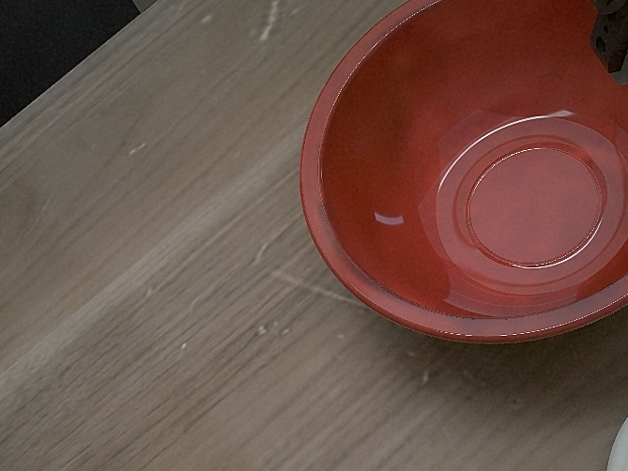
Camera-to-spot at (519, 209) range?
Approximately 69.8 cm.
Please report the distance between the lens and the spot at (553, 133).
Approximately 71.0 cm.
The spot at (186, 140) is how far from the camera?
Approximately 76.9 cm.
